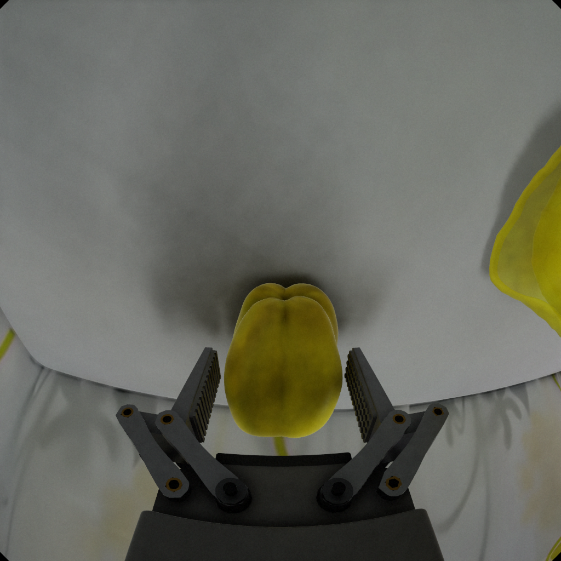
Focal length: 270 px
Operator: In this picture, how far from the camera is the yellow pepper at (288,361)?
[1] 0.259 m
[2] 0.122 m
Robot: [2] 0.122 m
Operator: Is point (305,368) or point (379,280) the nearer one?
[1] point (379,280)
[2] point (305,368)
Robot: [2] point (305,368)
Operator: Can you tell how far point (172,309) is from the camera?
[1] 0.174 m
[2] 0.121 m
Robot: [1] 0.174 m
